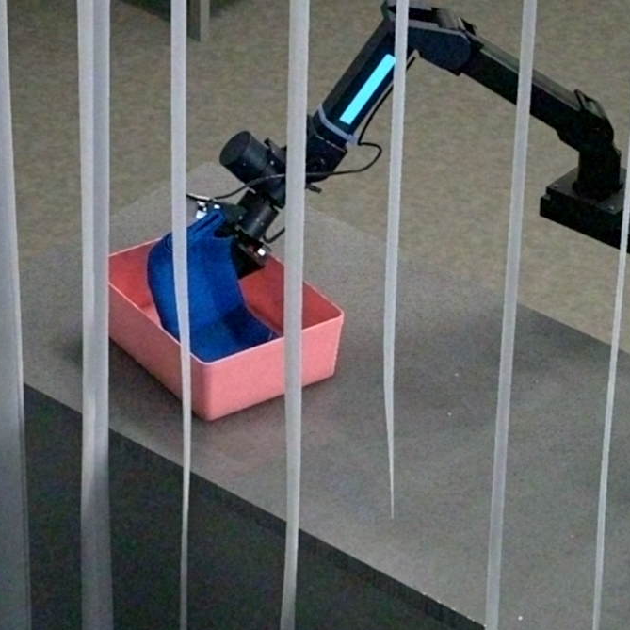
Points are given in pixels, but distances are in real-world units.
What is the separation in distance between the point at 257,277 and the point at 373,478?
1.466 ft

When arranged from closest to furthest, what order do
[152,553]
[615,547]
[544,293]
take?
[615,547] < [152,553] < [544,293]

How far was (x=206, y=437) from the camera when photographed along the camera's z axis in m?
4.377

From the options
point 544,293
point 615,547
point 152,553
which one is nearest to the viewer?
point 615,547

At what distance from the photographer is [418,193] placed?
255.45 inches

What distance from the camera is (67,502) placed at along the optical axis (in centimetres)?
454.6

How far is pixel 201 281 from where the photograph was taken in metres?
4.500

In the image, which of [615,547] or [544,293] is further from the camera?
[544,293]

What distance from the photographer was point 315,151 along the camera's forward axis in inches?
177.72

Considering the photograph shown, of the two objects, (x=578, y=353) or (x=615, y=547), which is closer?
(x=615, y=547)

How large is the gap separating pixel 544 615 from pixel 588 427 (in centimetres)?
42.4

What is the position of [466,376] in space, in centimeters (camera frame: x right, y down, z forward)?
(21.2, 8.6, 451.6)

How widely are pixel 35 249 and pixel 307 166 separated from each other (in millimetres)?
1843

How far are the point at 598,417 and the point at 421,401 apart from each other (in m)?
0.244

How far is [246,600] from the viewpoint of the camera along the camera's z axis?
14.347 ft

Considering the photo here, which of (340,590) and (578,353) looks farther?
(578,353)

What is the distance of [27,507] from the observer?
4613 mm

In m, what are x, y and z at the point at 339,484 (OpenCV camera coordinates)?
(0.033, 0.225, 4.293)

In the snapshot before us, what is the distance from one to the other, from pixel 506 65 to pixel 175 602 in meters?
0.876

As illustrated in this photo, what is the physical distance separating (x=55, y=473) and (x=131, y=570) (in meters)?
0.174

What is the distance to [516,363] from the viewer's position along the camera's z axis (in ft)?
14.916

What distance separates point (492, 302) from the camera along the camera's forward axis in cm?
467.6

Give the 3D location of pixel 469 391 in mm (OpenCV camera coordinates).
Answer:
(214, 106, 4485)
